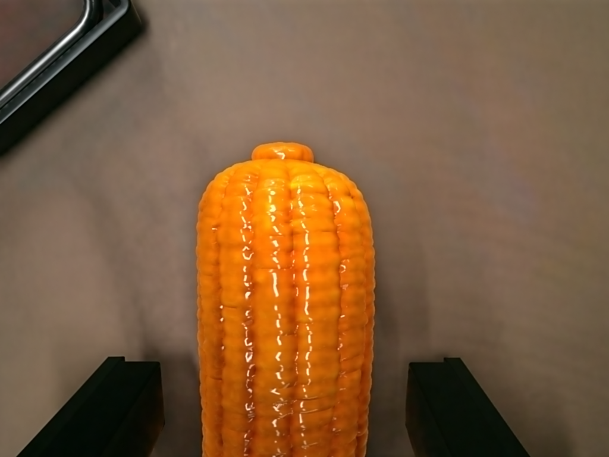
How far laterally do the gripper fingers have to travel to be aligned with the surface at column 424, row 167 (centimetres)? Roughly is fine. 4 to the right
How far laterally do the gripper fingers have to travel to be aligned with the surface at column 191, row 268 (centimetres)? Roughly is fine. 3 to the left
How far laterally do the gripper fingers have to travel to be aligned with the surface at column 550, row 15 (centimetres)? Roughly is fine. 9 to the right
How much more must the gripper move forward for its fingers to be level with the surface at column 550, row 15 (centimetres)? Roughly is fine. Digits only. 3
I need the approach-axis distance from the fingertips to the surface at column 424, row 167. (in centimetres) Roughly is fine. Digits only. 2
